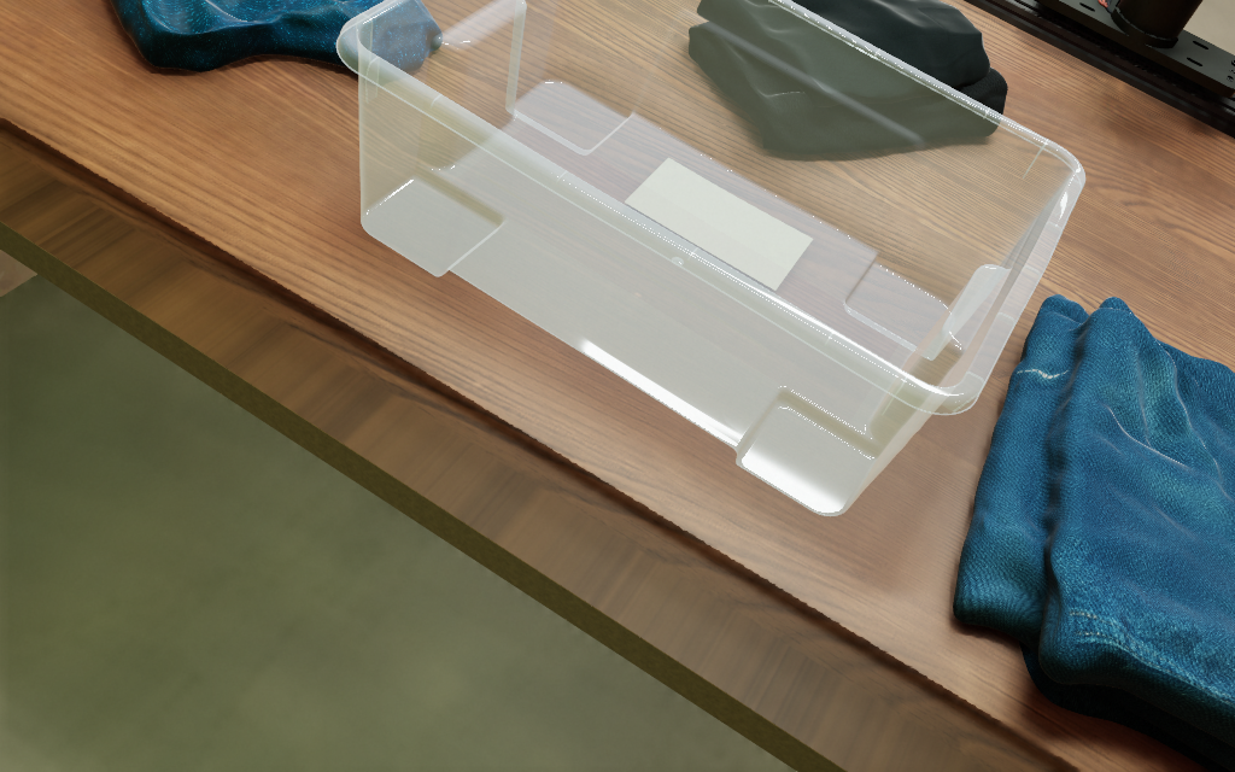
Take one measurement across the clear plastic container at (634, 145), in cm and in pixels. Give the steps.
Physical size ≈ 39.0 cm
Edge pixels: (356, 15), (997, 361)
Size in the image = sqrt((997 - 356)^2 + (361 - 15)^2) = 728 px
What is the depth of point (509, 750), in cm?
133.7
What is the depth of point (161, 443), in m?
1.484
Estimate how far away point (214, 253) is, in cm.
68.8
